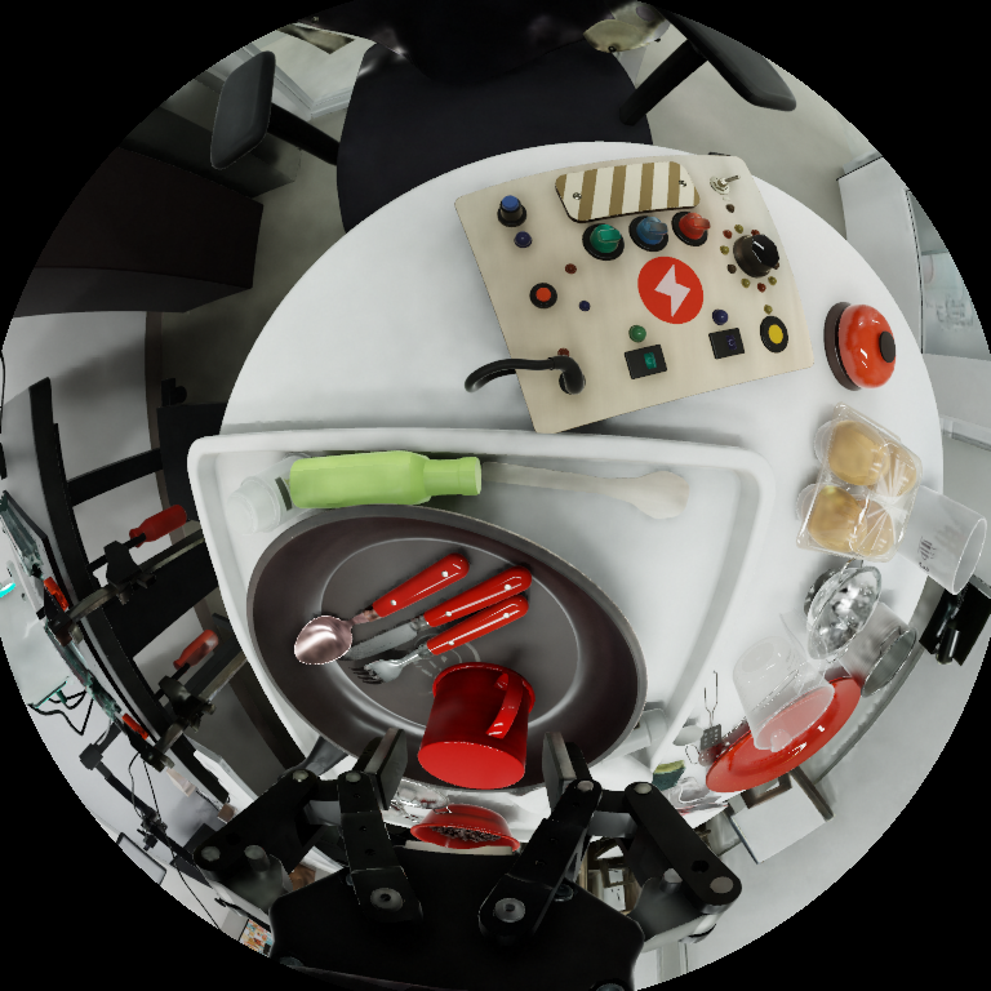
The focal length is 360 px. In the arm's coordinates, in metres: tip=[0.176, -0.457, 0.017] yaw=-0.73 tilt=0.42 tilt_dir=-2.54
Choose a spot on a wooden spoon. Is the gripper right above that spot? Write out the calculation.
Wooden spoon: pixel (665, 502)
Where the gripper would land: (498, 610)
Offset right in the picture ≈ 0.107 m
Offset up in the picture ≈ 0.078 m
Picture right, in the arm's axes = (cos(yaw), sin(yaw)) = (cos(-0.73), sin(-0.73)) = (0.745, -0.667)
Picture up, in the arm's axes = (-sin(yaw), cos(yaw)) = (0.667, 0.745)
Move = offset right * picture right + offset up * picture up = 0.107 * (0.745, -0.667) + 0.078 * (0.667, 0.745) = (0.132, -0.013) m
Goal = tip + move = (0.176, -0.457) + (0.132, -0.013) = (0.308, -0.470) m
Length of the move = sqrt(0.132^2 + (-0.013)^2) = 0.133 m
Lined up (within 0.02 m)? 0.133 >= 0.02, so no
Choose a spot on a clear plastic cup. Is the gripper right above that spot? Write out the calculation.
Clear plastic cup: pixel (798, 685)
Where the gripper would land: (498, 610)
Offset right in the picture ≈ 0.232 m
Offset up in the picture ≈ -0.038 m
Picture right, in the arm's axes = (cos(yaw), sin(yaw)) = (cos(-0.73), sin(-0.73)) = (0.745, -0.667)
Picture up, in the arm's axes = (-sin(yaw), cos(yaw)) = (0.667, 0.745)
Move = offset right * picture right + offset up * picture up = 0.232 * (0.745, -0.667) + (-0.038) * (0.667, 0.745) = (0.147, -0.183) m
Goal = tip + move = (0.176, -0.457) + (0.147, -0.183) = (0.323, -0.640) m
Length of the move = sqrt(0.147^2 + (-0.183)^2) = 0.235 m
Lined up (within 0.02 m)? 0.235 >= 0.02, so no
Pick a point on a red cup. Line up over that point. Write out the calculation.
Red cup: pixel (467, 705)
Where the gripper would land: (498, 610)
Offset right in the picture ≈ -0.019 m
Offset up in the picture ≈ -0.068 m
Picture right, in the arm's axes = (cos(yaw), sin(yaw)) = (cos(-0.73), sin(-0.73)) = (0.745, -0.667)
Picture up, in the arm's axes = (-sin(yaw), cos(yaw)) = (0.667, 0.745)
Move = offset right * picture right + offset up * picture up = -0.019 * (0.745, -0.667) + (-0.068) * (0.667, 0.745) = (-0.060, -0.038) m
Goal = tip + move = (0.176, -0.457) + (-0.060, -0.038) = (0.116, -0.495) m
Length of the move = sqrt((-0.060)^2 + (-0.038)^2) = 0.071 m
Lined up before moving (within 0.02 m)? 0.071 >= 0.02, so no
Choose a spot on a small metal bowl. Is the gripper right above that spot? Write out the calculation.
Small metal bowl: pixel (825, 613)
Where the gripper would land: (498, 610)
Offset right in the picture ≈ 0.319 m
Offset up in the picture ≈ -0.030 m
Picture right, in the arm's axes = (cos(yaw), sin(yaw)) = (cos(-0.73), sin(-0.73)) = (0.745, -0.667)
Picture up, in the arm's axes = (-sin(yaw), cos(yaw)) = (0.667, 0.745)
Move = offset right * picture right + offset up * picture up = 0.319 * (0.745, -0.667) + (-0.030) * (0.667, 0.745) = (0.218, -0.235) m
Goal = tip + move = (0.176, -0.457) + (0.218, -0.235) = (0.394, -0.692) m
Length of the move = sqrt(0.218^2 + (-0.235)^2) = 0.321 m
Lined up (within 0.02 m)? 0.321 >= 0.02, so no
